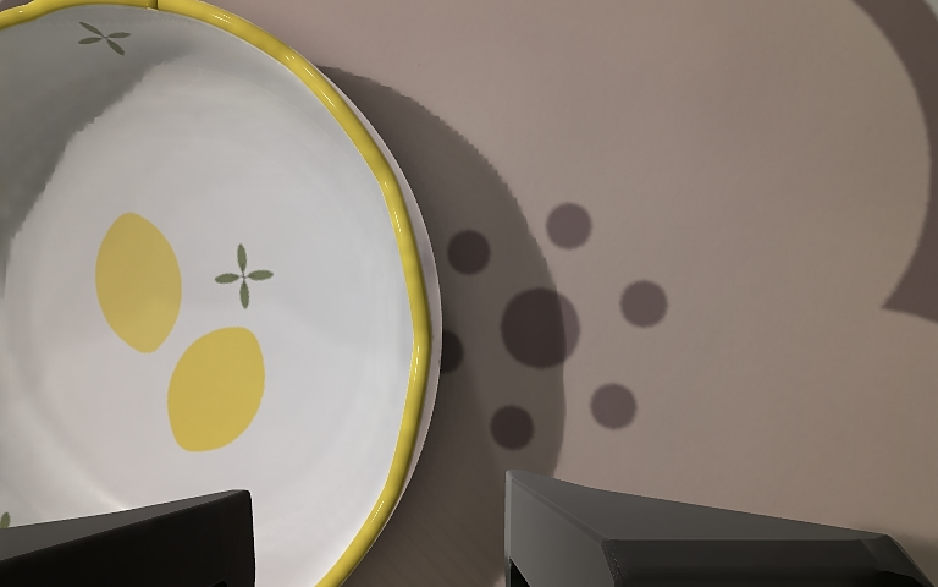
The forward offset of pixel (933, 179) from the gripper's fingertips along the approach axis is 7.9 cm.
To reach pixel (933, 179), the hand has to go right.
For the arm to point straight at pixel (279, 105), its up/down shift in the gripper's own frame is 4.9 cm up.
The forward offset of pixel (54, 11) from the gripper's fingertips along the approach axis is 9.5 cm.
